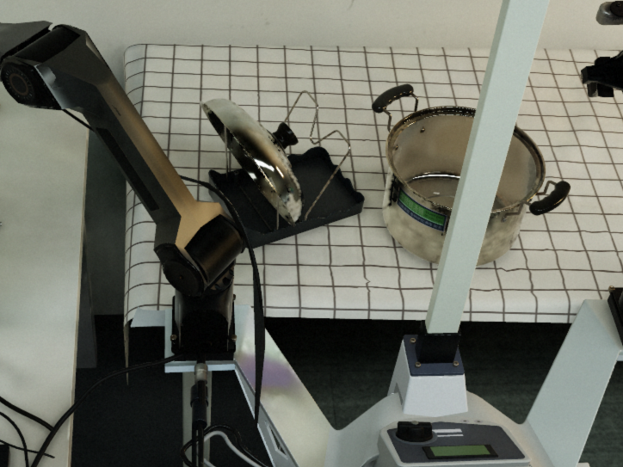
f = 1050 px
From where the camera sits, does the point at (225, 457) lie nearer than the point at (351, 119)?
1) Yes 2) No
2)
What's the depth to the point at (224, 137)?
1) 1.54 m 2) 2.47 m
1)
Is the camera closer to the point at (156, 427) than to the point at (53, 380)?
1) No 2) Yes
1)
